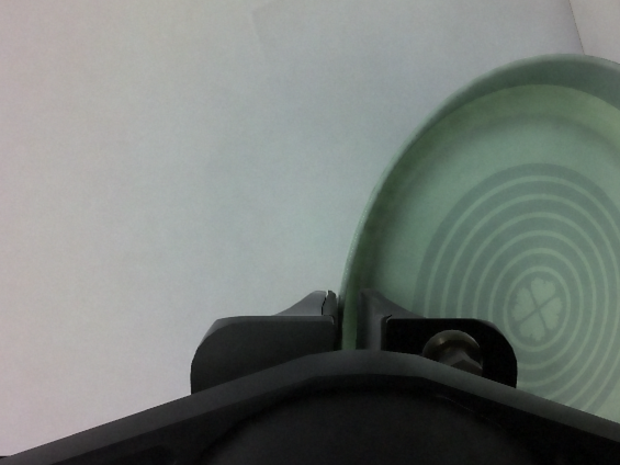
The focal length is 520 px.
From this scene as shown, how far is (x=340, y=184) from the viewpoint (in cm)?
31.7

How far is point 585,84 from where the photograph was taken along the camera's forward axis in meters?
0.189

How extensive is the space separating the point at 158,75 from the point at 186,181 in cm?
6.0

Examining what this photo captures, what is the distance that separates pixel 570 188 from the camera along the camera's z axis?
19.9 centimetres

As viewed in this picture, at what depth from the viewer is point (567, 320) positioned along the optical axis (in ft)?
0.667

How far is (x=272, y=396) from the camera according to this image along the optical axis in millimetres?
65

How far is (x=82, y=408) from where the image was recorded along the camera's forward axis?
264mm

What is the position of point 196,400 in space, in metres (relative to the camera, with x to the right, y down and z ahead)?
(-0.015, 0.022, 0.070)

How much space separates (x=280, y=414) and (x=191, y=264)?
23.1 cm

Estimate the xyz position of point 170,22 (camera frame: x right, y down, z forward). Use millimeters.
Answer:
(-78, -117, 291)

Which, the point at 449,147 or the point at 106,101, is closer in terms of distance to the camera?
the point at 449,147

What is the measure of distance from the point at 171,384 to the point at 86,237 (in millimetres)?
88

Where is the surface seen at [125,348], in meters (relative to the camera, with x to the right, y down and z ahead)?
(-0.095, 0.059, 0.272)

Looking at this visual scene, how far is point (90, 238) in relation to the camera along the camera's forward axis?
270mm

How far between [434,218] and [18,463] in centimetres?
14.0

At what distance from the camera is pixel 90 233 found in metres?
0.270

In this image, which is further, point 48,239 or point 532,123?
point 48,239

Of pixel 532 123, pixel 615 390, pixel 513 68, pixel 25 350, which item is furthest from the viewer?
pixel 25 350

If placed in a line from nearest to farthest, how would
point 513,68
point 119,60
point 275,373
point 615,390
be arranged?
point 275,373 → point 513,68 → point 615,390 → point 119,60

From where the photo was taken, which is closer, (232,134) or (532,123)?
(532,123)

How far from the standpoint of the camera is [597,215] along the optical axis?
8.07 inches

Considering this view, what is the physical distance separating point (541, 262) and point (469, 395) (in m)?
0.150

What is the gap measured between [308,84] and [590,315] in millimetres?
200
